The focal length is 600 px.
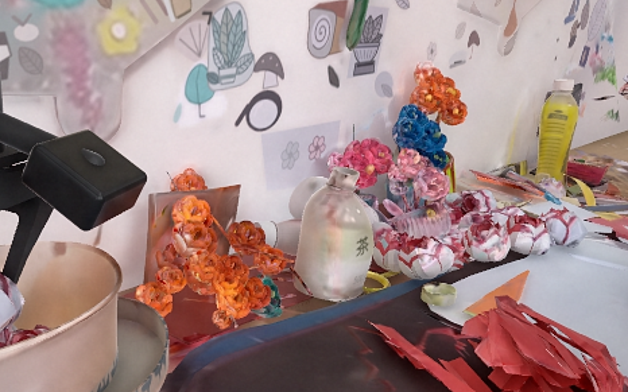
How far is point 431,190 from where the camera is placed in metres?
0.73

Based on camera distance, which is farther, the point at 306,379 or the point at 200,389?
the point at 306,379

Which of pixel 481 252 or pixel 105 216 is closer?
pixel 105 216

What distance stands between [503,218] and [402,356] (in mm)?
357

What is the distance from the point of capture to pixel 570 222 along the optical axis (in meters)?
0.75

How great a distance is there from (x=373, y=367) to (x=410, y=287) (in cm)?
18.4

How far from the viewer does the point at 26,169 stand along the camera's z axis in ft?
0.84

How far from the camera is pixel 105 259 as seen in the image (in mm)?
405

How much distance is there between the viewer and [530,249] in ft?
2.36

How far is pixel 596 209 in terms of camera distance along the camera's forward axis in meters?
0.93

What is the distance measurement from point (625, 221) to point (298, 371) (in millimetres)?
642

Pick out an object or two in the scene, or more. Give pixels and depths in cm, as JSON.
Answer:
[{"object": "whitish bottle", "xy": [347, 249], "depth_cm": 57.2}, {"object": "shallow round dish", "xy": [132, 369], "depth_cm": 38.4}]

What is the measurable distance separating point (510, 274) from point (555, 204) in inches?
11.16

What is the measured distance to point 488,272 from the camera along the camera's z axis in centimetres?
66.4

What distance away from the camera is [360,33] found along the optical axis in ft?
2.44

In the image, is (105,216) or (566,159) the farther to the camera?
(566,159)

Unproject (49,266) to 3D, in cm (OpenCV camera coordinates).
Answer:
(-19.8, 5.2, 43.0)

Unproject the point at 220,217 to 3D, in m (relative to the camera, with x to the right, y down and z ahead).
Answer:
(-0.095, 0.022, 0.601)
